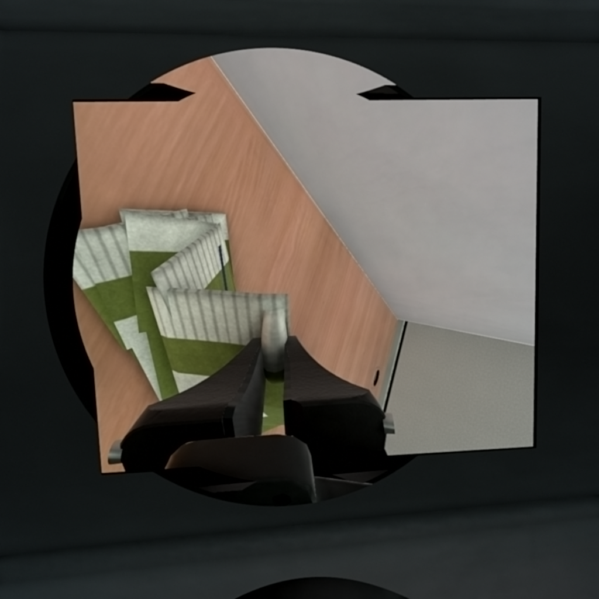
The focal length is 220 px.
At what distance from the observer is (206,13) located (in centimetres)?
1.1

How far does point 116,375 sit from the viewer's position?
166mm

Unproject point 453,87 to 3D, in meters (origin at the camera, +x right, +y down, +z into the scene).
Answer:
(0.009, -0.012, 0.013)

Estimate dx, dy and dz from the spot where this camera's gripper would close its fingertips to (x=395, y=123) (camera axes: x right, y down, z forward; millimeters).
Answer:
(95, -180, 65)

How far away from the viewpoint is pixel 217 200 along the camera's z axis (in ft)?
0.68

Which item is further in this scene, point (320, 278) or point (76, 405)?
point (320, 278)

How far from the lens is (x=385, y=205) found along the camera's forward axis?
287 millimetres

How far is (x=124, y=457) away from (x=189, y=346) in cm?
9.1

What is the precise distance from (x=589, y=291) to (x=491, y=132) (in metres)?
0.24

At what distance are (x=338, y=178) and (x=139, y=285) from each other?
23.9cm

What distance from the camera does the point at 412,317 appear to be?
747 mm

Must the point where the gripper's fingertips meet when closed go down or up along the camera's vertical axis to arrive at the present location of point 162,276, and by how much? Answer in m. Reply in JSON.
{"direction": "up", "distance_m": 0.041}

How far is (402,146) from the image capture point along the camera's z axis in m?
0.21

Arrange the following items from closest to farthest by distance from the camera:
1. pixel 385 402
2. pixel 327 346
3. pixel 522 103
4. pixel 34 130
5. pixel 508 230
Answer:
pixel 34 130, pixel 522 103, pixel 508 230, pixel 327 346, pixel 385 402

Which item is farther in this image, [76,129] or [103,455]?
[103,455]

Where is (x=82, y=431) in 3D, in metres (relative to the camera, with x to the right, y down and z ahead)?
(-0.012, 0.007, 0.012)

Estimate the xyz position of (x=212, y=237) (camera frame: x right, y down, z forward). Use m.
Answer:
(-0.067, -0.047, 0.169)

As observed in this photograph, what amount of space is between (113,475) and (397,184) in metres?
0.30

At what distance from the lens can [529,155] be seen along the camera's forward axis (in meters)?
0.18

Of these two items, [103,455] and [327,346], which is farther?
[327,346]

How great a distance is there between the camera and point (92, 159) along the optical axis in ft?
0.46

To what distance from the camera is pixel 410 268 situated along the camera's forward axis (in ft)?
1.41

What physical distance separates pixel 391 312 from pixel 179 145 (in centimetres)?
71.3

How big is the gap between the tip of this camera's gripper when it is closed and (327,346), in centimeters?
30.9

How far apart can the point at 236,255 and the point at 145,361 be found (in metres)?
0.12

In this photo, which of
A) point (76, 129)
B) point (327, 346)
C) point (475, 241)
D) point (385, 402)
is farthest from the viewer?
point (385, 402)

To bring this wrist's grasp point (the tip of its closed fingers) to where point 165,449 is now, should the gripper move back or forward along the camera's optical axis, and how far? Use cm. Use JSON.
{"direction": "back", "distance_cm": 7.5}
